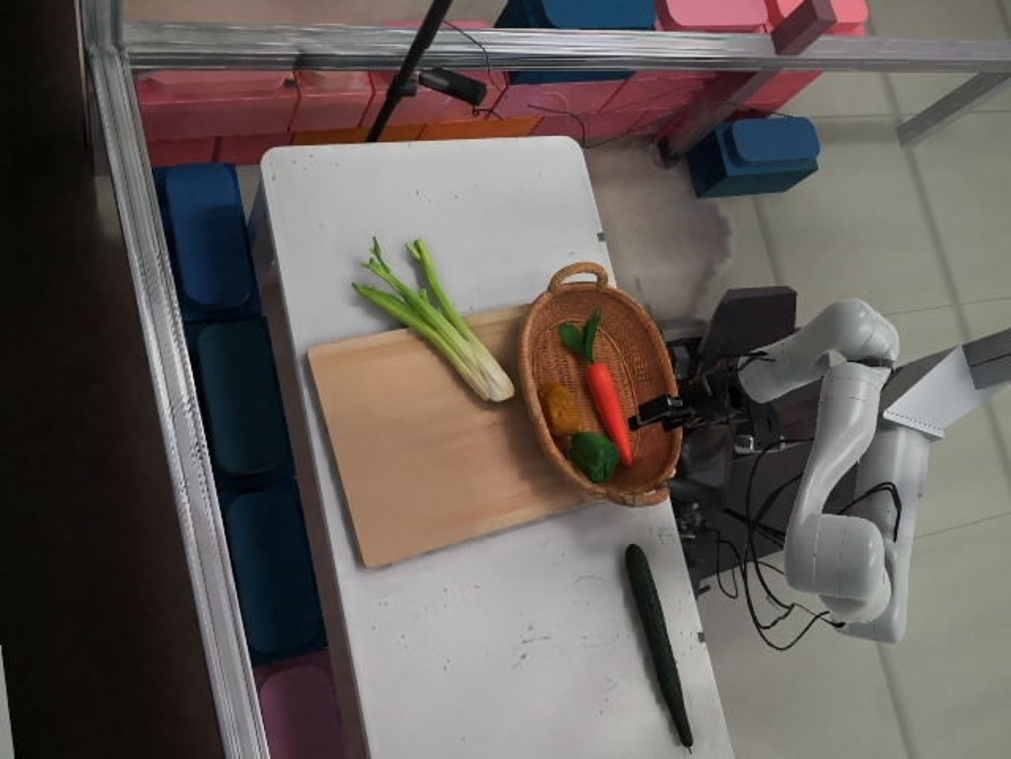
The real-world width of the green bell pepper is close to 0.09 m.
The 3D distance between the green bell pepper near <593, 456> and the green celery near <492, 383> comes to 0.20 m.
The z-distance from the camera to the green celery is 1.54 m.
